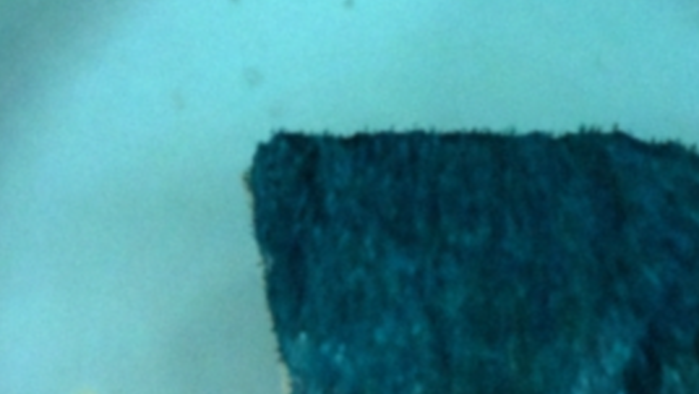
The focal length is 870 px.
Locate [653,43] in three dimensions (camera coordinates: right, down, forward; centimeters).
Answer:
(5.1, -2.6, 14.2)

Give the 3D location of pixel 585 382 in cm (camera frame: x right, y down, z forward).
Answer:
(2.3, 1.8, 8.2)

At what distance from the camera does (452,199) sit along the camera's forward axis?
87 millimetres

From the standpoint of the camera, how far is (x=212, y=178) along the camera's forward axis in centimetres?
14.9

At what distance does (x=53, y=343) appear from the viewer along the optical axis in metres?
0.15

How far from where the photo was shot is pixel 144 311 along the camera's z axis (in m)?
0.15

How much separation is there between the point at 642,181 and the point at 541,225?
1.1cm

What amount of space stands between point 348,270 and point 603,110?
7.2cm

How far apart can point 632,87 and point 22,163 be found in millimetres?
104

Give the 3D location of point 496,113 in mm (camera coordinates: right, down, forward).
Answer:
(25, -14, 144)

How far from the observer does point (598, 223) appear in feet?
0.28

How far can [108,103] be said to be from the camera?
154 millimetres

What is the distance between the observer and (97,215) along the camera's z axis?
0.494 ft

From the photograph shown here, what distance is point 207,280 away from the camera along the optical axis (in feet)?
0.48

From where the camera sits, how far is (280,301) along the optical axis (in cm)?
8.7
